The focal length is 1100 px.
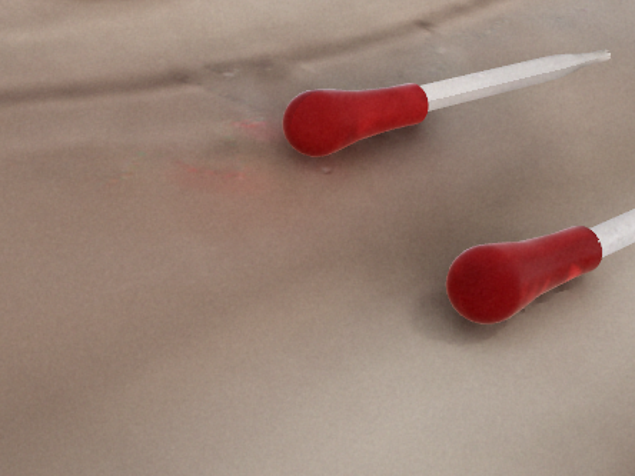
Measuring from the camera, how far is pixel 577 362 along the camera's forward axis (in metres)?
0.215

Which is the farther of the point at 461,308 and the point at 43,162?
the point at 43,162

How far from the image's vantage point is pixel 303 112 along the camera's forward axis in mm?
247

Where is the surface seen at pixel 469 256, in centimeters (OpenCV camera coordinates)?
(2.9, 0.4, 21.1)

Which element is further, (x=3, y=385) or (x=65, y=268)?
(x=65, y=268)

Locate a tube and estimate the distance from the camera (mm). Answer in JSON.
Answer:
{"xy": [631, 222], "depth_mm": 241}

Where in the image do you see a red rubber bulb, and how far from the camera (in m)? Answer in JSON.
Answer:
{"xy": [495, 288], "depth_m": 0.207}

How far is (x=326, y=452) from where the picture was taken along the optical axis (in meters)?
0.185

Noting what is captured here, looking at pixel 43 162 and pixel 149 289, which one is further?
pixel 43 162

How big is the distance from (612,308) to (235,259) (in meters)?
0.080

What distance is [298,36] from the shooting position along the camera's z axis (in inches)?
12.03

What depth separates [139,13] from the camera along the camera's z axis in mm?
301

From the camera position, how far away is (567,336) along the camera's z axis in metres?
0.220

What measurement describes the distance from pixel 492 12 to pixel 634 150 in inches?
3.07

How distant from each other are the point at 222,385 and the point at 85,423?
0.025m

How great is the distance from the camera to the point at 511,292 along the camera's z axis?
20.8 centimetres

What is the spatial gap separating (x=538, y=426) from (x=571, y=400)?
1.1cm

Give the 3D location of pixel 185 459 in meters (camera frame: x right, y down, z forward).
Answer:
(-0.022, 0.036, 0.179)

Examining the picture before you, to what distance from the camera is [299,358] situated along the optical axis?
0.664 ft
